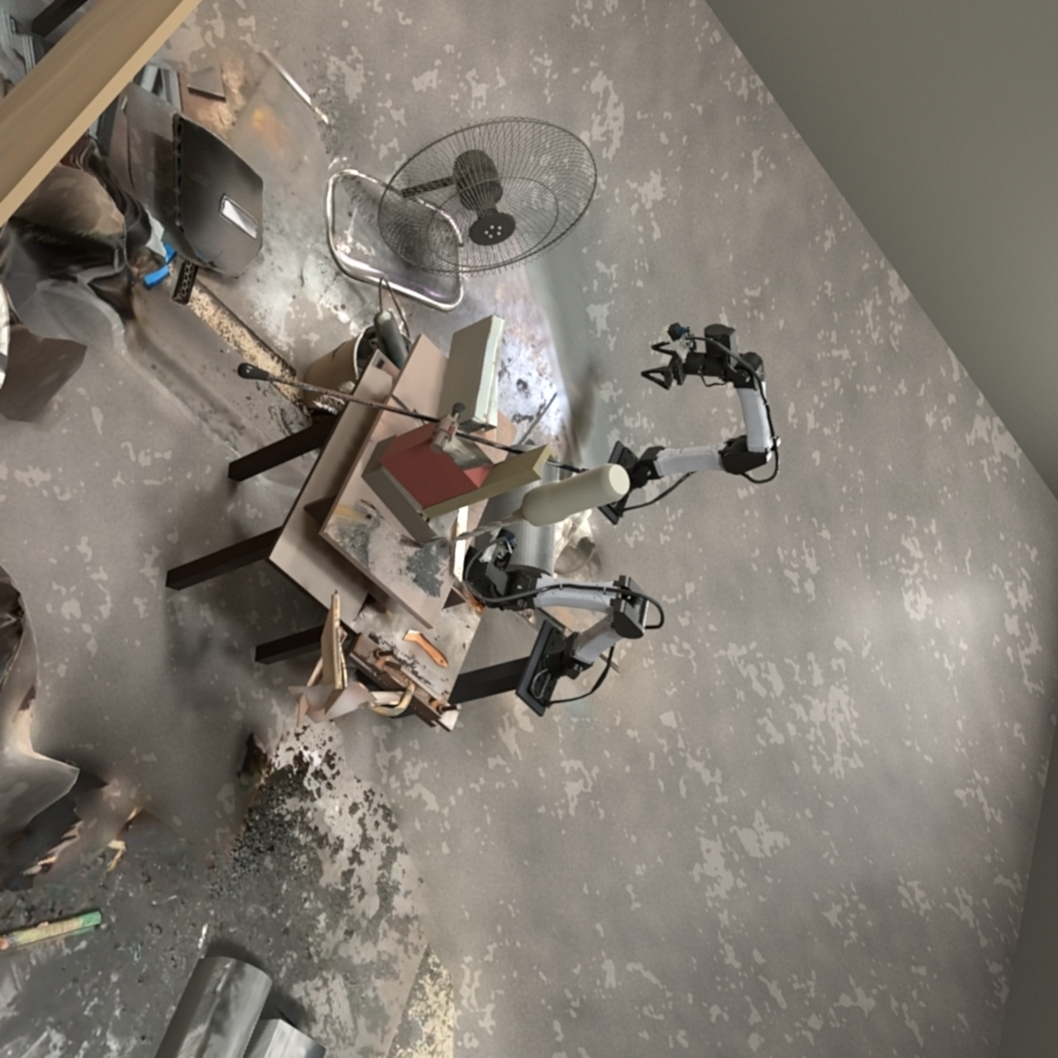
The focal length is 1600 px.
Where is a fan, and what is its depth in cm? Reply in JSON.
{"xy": [483, 183], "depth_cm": 438.1}
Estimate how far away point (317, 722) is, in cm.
340.0
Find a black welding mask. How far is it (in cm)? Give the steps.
Pixel: (201, 214)
Endpoints: (217, 136), (220, 271)
Span in the image = √((220 − 217)² + (271 − 136)²) = 135 px
True span ≈ 35.1 cm
Depth = focal length × true span / span in the image = 1600 × 35.1 / 135 = 416.0 cm
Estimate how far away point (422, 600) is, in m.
3.38
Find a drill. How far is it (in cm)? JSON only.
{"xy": [437, 464], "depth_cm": 323.2}
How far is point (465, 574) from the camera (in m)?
3.46
